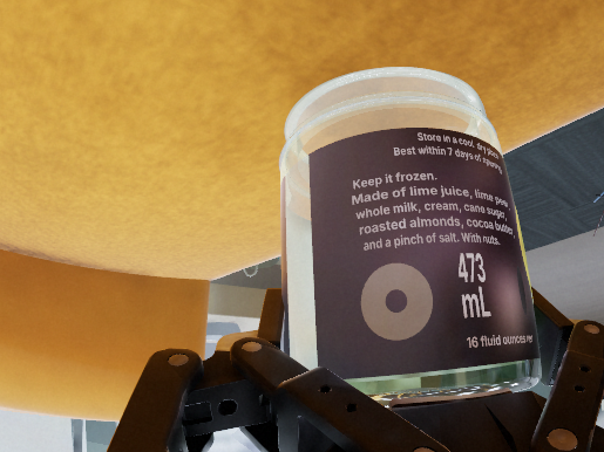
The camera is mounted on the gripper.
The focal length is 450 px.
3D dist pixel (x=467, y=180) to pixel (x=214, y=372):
86 mm
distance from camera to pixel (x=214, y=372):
109 mm
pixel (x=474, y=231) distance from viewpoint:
114 mm
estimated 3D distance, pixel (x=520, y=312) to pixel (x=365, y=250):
47 mm
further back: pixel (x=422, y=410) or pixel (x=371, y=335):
pixel (x=371, y=335)
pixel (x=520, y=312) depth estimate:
112 mm
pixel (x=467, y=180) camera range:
119 mm
